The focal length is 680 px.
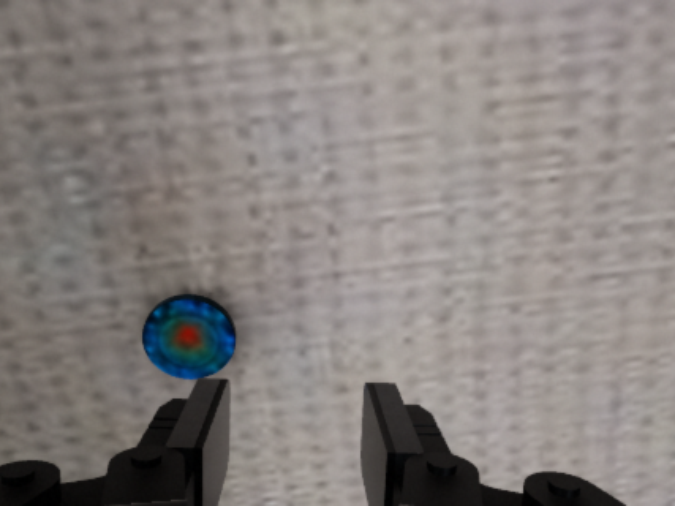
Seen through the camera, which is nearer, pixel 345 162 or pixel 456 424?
pixel 345 162

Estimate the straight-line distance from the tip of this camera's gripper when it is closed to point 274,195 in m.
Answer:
0.07

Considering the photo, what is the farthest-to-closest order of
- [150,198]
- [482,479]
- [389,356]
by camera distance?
[482,479], [389,356], [150,198]

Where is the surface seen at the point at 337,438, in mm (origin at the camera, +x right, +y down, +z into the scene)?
(0, 63, 233)

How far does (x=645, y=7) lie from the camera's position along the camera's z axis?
184 millimetres

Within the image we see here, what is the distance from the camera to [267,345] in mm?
217

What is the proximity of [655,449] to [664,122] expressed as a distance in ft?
0.39

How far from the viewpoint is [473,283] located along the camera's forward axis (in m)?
0.21

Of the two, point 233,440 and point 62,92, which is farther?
point 233,440

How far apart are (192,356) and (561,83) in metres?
0.13

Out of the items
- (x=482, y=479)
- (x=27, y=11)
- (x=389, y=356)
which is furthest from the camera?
(x=482, y=479)

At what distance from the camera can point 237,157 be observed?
192mm

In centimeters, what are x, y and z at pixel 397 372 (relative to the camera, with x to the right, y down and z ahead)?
(2.0, 3.9, 22.4)

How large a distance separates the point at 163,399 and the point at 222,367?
27mm

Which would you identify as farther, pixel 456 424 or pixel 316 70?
pixel 456 424

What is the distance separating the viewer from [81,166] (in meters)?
0.19

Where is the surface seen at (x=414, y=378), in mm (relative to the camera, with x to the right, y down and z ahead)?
(25, 41, 226)

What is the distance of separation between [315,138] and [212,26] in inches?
1.59

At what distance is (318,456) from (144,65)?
0.14 meters

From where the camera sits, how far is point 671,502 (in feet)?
0.84

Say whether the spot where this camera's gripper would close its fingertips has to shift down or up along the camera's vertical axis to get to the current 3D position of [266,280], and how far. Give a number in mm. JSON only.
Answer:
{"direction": "up", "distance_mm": 31}

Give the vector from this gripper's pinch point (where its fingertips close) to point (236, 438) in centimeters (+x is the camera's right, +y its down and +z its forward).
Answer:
(-2.5, 2.3, 8.0)

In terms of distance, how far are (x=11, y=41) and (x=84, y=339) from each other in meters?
0.09

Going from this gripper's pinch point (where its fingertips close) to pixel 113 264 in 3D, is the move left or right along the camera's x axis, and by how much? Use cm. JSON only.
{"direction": "left", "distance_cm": 5.8}

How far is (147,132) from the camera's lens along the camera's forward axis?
0.19 m

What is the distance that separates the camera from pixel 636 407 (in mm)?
236

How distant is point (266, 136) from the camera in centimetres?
19.0
